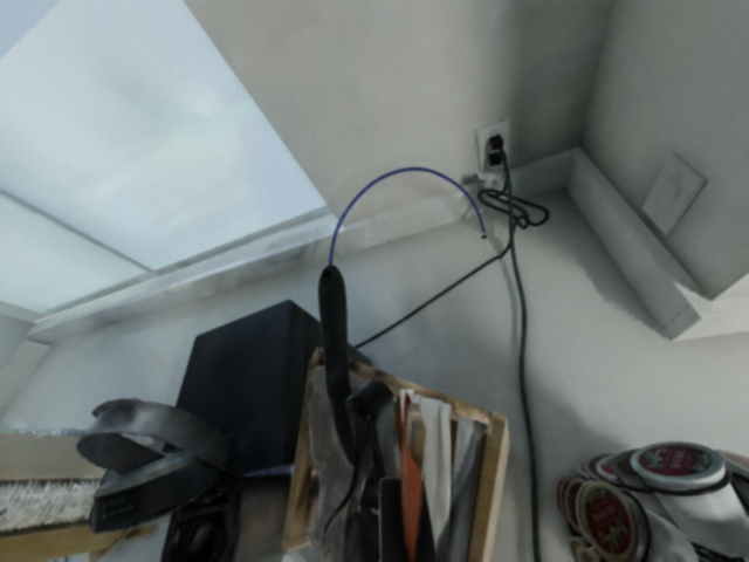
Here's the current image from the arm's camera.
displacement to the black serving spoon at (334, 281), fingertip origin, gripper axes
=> left: 4.6 centimetres; up: 2.2 centimetres; forward: 16.6 centimetres
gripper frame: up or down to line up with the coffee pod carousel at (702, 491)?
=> down
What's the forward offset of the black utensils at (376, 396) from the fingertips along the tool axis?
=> 8.1 centimetres
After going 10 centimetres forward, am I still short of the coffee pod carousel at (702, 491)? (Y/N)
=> N
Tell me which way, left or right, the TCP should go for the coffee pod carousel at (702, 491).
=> right
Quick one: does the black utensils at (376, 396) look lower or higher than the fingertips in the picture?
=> higher
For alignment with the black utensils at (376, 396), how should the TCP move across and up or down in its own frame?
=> left: 0.8 centimetres; down: 3.1 centimetres
